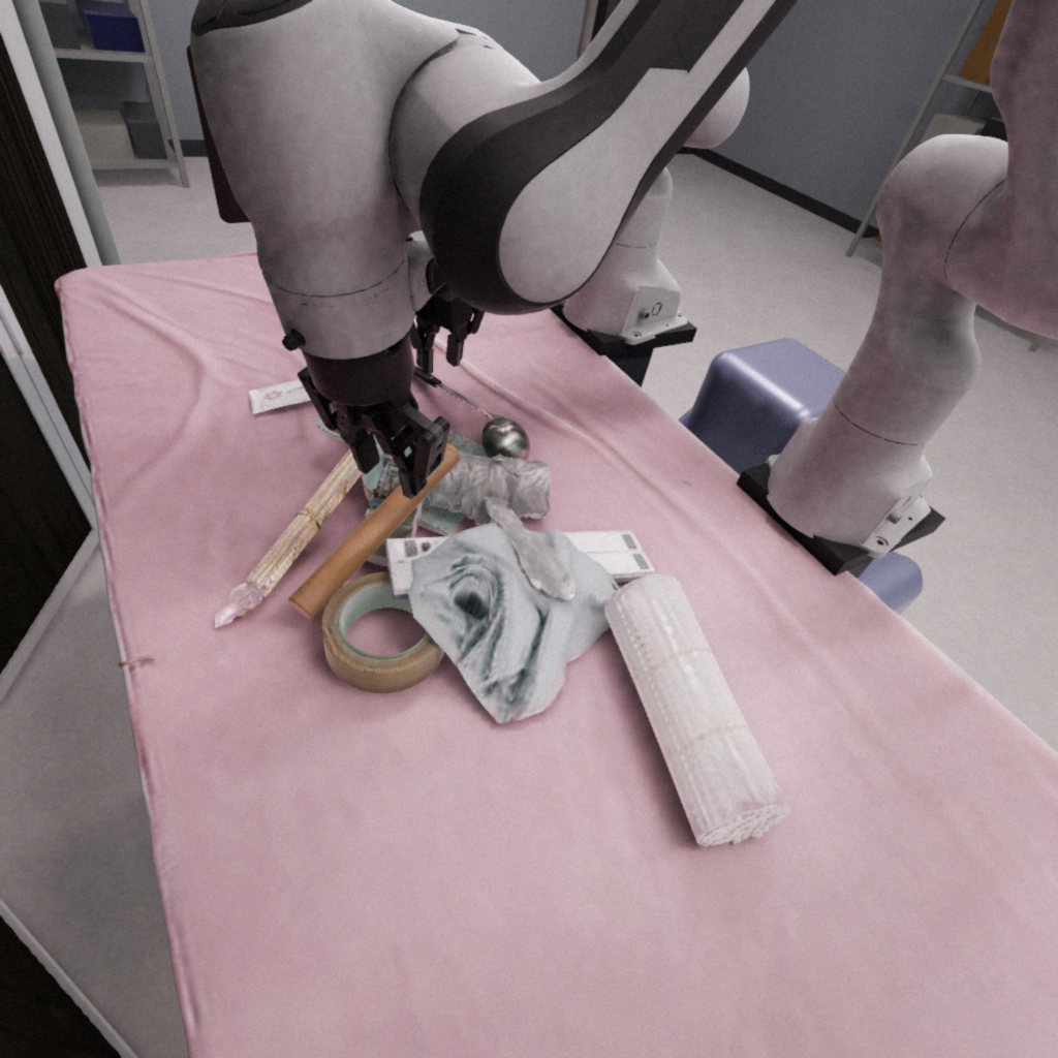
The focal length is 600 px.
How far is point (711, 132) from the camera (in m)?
0.76
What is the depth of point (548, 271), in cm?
29.1
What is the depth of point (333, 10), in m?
0.26
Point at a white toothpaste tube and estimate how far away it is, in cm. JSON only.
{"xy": [270, 402], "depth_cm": 76.1}
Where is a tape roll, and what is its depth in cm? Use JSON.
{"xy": [378, 585], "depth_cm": 55.5}
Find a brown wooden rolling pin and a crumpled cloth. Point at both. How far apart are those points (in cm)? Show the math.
Brown wooden rolling pin: pixel (314, 591), depth ≈ 52.3 cm
Crumpled cloth: pixel (493, 623), depth ≈ 53.4 cm
Difference across the image ≈ 15.7 cm
Depth difference = 53.4 - 52.3 = 1.1 cm
Total distance = √(difference across the image² + depth difference²) = √(15.7² + 1.1²) = 15.7 cm
